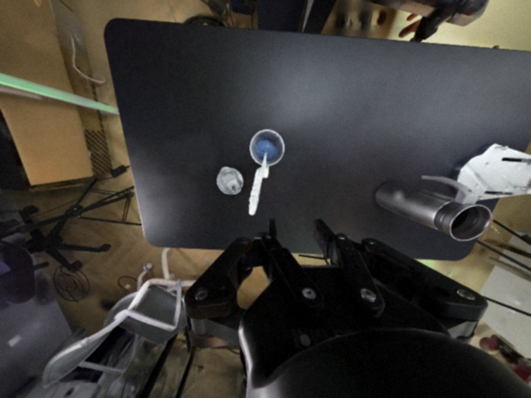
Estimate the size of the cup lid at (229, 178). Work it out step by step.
Real span ≈ 8.9 cm
Edges: (227, 193), (232, 168)
Span in pixels = √((232 − 227)² + (193 − 168)²) = 25 px
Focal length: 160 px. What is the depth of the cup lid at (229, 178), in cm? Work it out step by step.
Distance = focal length × real span / span in pixels = 160 × 8.9 / 25 = 57.0 cm
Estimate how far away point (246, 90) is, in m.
0.45
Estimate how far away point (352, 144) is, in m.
0.50
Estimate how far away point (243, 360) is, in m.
0.06
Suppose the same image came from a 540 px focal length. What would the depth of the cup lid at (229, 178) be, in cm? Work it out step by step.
Distance = focal length × real span / span in pixels = 540 × 8.9 / 25 = 192.2 cm
